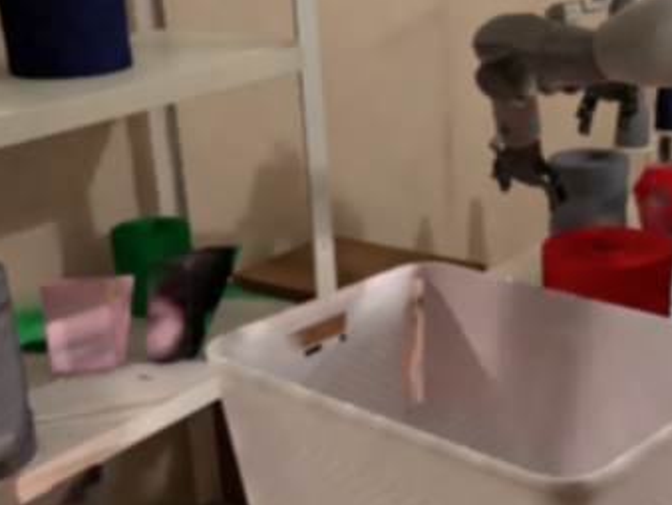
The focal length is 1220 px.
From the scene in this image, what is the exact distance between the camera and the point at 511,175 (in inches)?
64.27

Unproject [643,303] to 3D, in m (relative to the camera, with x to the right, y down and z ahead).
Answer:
(0.381, 0.062, 1.486)

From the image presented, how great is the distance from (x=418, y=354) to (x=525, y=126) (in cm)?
31.4

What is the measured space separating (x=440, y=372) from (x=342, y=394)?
0.141m

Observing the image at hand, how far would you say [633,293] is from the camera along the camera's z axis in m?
1.477

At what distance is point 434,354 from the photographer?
1.474 meters

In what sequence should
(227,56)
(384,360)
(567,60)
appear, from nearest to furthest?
(567,60) → (384,360) → (227,56)

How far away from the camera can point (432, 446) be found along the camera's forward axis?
1018 millimetres

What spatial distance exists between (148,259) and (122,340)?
7.35 inches

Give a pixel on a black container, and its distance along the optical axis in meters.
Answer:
(195,299), 1.687 meters

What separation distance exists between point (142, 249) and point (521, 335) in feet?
2.205

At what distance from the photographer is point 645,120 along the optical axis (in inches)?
87.80

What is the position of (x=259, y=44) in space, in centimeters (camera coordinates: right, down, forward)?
(-10.2, -28.2, 170.4)

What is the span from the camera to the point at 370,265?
6.913ft

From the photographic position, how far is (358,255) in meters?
2.163

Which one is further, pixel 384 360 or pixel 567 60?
pixel 384 360

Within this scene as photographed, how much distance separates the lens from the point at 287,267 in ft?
6.971

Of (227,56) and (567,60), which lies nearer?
(567,60)
